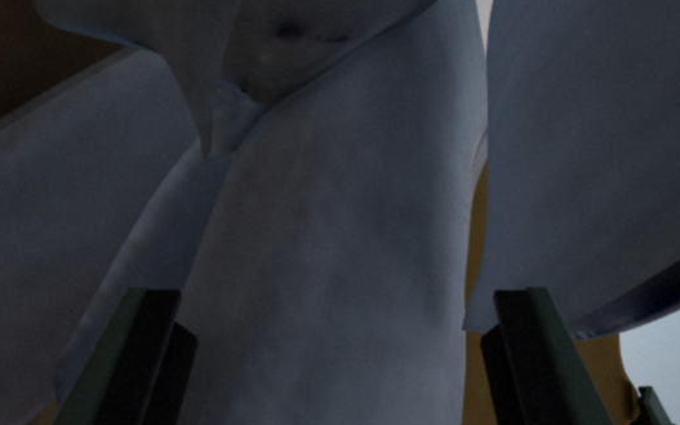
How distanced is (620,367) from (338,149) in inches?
16.60

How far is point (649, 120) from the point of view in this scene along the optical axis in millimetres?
148

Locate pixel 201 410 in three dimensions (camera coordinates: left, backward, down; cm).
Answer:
(3.9, -14.5, 5.6)

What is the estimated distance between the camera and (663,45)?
0.474 feet

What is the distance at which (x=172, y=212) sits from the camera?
0.331 metres

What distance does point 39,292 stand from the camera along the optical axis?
0.332 meters

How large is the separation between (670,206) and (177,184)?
29.7 centimetres

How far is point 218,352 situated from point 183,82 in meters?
0.123

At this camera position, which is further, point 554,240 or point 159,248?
point 159,248

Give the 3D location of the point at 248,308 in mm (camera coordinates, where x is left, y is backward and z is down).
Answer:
(29, -162, 31)

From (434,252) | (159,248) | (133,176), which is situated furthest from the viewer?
(133,176)

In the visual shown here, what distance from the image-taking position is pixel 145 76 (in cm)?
39.3

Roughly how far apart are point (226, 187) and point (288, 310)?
0.077 metres

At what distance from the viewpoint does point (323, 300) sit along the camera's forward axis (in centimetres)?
17.4

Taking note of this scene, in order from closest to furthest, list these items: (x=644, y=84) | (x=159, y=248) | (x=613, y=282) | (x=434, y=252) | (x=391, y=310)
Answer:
1. (x=644, y=84)
2. (x=613, y=282)
3. (x=391, y=310)
4. (x=434, y=252)
5. (x=159, y=248)

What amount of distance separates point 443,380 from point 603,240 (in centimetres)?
12.4

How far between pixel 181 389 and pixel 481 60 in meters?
0.407

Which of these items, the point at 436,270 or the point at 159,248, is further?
the point at 159,248

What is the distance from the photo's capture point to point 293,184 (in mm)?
190

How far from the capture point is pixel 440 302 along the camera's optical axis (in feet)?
0.835

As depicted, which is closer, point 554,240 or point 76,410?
point 76,410

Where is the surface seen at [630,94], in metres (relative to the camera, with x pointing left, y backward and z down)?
(-0.091, -0.154, -0.037)

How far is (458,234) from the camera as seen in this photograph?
1.024 feet
